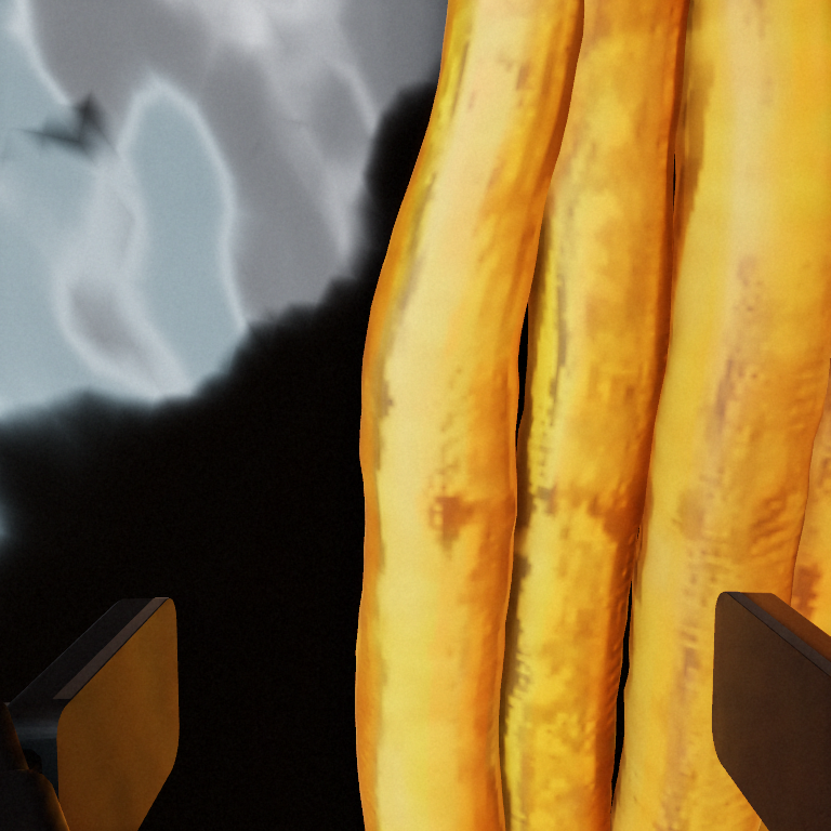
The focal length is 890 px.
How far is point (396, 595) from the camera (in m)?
0.20
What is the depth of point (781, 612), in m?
0.10
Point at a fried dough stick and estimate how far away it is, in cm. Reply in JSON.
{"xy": [491, 629], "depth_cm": 20.4}
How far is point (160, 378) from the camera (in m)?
0.20
